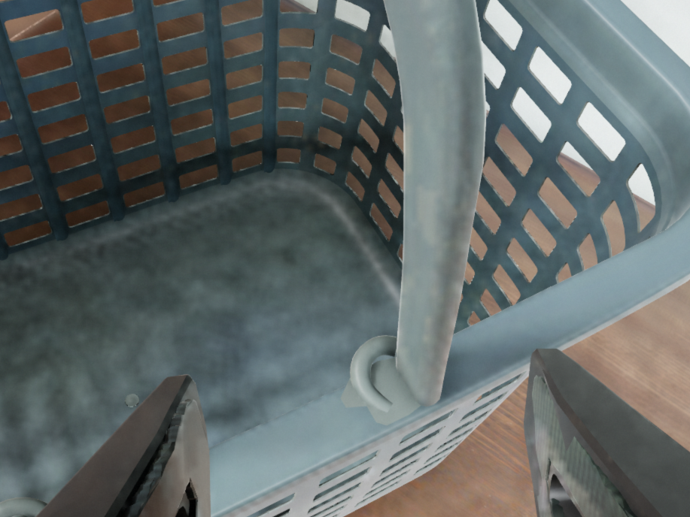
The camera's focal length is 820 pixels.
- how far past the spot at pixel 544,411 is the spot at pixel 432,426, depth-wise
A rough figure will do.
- That's about 24 cm.
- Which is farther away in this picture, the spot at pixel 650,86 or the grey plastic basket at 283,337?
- The grey plastic basket at 283,337 is deeper.
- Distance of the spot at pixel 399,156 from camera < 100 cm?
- yes
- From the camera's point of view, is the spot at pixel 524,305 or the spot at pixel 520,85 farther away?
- The spot at pixel 520,85 is deeper.
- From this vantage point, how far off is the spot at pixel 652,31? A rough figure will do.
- The camera is 31 cm from the spot at pixel 652,31.
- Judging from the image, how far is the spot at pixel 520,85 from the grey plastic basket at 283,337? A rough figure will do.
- Estimated: 22 cm.
